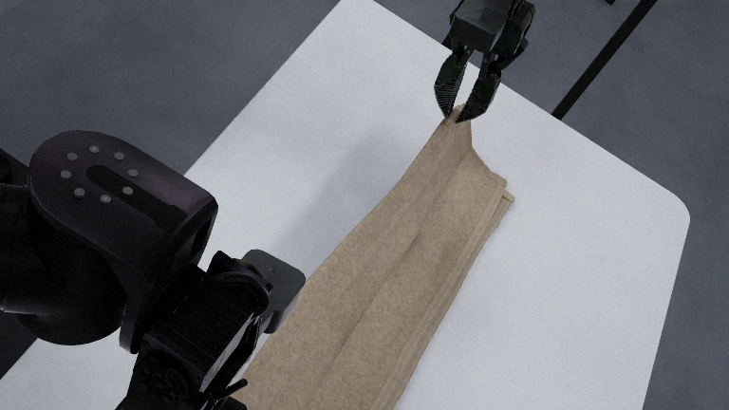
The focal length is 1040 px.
**Question:** Range to the surface at (9, 329)? Answer in cm.
**Answer:** approx. 149.2cm

**Question:** Can you tell how far the surface at (147, 348) is from the camera? Answer in cm.
**Answer:** approx. 60.5cm

**Question:** Work out how much farther the surface at (516, 40) lies from the camera than the surface at (178, 312) does. Answer in cm.
**Answer:** approx. 54.2cm

**Question:** What depth does the camera see the surface at (681, 356) at? Answer in cm.
**Answer:** approx. 253.5cm

**Question:** What's the distance between the surface at (9, 329) and the surface at (516, 40)? Answer in cm.
**Answer:** approx. 83.8cm

